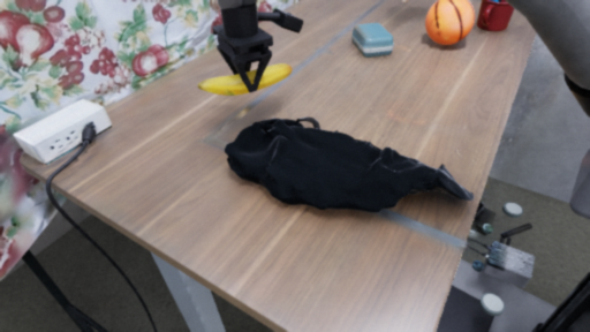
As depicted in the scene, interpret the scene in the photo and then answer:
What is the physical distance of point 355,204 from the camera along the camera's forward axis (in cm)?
49.6

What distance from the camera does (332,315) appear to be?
0.413 m

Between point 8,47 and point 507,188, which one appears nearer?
point 8,47

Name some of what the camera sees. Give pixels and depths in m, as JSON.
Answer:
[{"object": "white power strip", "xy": [59, 140], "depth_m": 0.641}, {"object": "yellow banana", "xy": [220, 83], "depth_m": 0.625}, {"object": "teal case", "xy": [373, 42], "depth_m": 0.884}, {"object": "orange ball", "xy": [448, 15], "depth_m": 0.872}]

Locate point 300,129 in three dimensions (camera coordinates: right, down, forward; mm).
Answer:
(8, -57, 570)

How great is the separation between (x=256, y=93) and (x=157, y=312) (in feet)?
3.241

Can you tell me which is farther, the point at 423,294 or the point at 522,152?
the point at 522,152

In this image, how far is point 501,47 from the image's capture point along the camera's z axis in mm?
927

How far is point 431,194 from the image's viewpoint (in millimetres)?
550

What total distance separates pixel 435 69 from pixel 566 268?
1.118 m

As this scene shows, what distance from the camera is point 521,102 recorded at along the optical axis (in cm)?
153.0

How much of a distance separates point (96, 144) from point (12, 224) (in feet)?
0.736

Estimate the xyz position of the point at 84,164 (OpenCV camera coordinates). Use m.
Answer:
(-0.371, -0.003, 0.637)

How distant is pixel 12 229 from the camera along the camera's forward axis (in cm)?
69.2

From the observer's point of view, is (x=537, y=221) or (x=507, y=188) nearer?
(x=537, y=221)

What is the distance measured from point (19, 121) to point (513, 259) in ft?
4.049

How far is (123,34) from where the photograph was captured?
2.529 ft

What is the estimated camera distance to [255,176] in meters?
0.559
